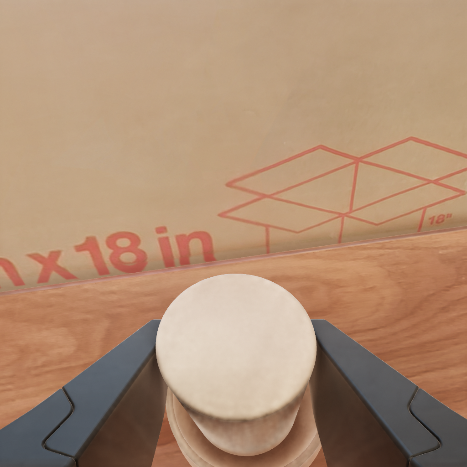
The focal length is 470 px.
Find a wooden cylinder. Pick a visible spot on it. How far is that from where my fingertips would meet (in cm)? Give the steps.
Where the fingertips would meet: pixel (231, 340), depth ≈ 11.1 cm
Wooden cylinder: pixel (241, 360), depth ≈ 8.9 cm
Ahead = object depth − fingertip depth = 8.9 − 11.1 = -2.2 cm
Right of the fingertips ≈ 0.2 cm
Down from the fingertips ≈ -0.1 cm
Total distance = √(ahead² + right² + down²) = √((-2.2)² + 0.2² + (-0.1)²) = 2.2 cm
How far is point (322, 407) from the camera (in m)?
0.09
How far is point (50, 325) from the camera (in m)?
0.27
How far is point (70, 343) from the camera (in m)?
0.27
